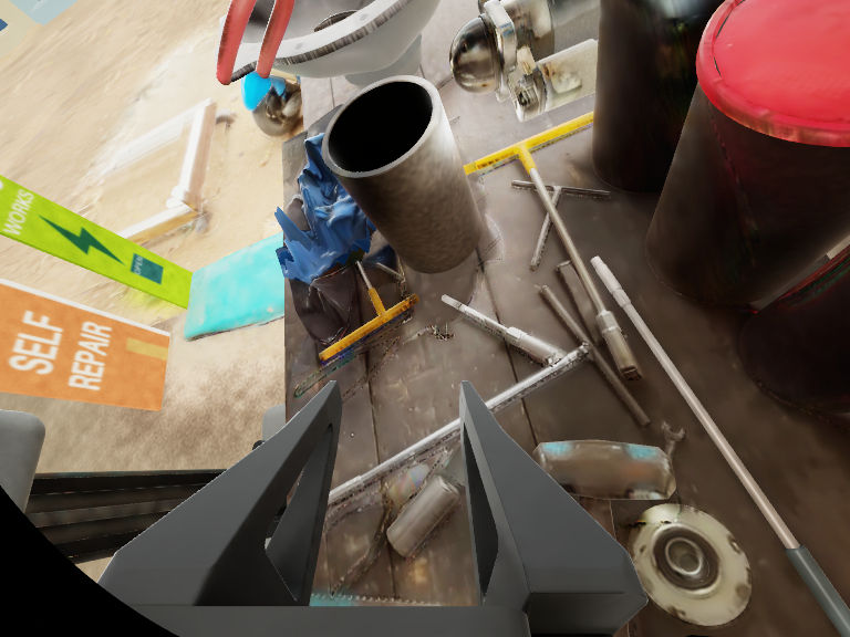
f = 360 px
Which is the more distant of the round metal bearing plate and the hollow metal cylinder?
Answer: the hollow metal cylinder
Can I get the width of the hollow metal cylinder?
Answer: approximately 0.091 m
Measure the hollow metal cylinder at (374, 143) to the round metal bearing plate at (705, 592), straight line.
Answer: approximately 0.392 m
